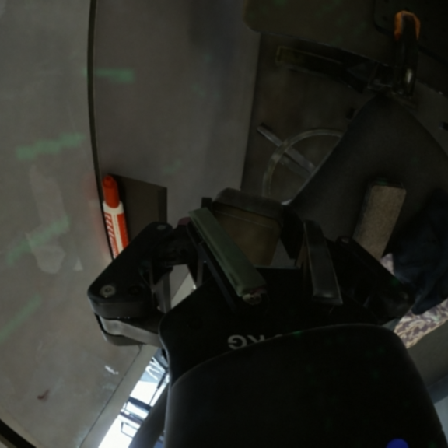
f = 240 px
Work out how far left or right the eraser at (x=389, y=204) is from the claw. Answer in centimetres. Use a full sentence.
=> The horizontal offset in the image from the tool tip to the eraser at (x=389, y=204) is 20.9 centimetres to the right.
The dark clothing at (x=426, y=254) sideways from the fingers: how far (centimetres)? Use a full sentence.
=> The lateral move that lines the hand up with the dark clothing at (x=426, y=254) is 28.2 centimetres to the right.
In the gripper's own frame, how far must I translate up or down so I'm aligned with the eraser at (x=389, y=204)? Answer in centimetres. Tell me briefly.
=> Move 2.4 centimetres down.
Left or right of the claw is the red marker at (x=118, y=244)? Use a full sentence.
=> In this image, the red marker at (x=118, y=244) sits on the gripper's left.
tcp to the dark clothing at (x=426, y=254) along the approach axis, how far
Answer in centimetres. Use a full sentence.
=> The gripper's remaining advance to be level with the dark clothing at (x=426, y=254) is 3.3 centimetres.
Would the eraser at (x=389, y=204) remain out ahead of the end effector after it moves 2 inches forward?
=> Yes.
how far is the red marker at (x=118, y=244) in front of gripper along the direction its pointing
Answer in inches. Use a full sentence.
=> Measured along the approach axis, the fingertips are short of the red marker at (x=118, y=244) by 2.9 inches.
